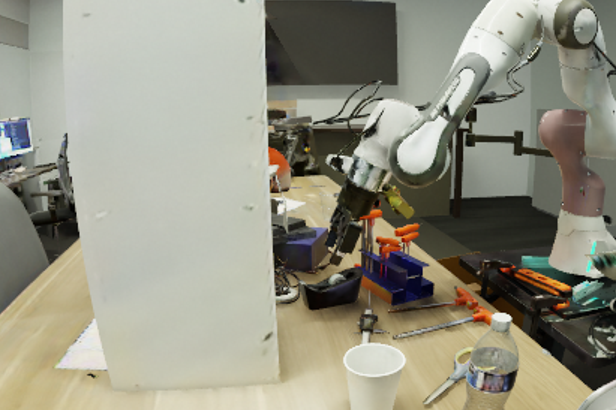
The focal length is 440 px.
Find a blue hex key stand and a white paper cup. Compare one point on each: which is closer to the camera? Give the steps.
Blue hex key stand: at (396, 282), depth ≈ 104.3 cm
White paper cup: at (373, 371), depth ≈ 64.8 cm
Depths: 64.8 < 104.3
Closer: white paper cup
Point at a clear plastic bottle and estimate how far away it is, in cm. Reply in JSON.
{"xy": [486, 386], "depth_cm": 50.4}
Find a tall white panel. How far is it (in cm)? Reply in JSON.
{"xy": [210, 325], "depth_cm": 67.8}
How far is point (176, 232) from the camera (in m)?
0.632
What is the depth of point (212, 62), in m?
0.576
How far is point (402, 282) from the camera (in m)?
1.019
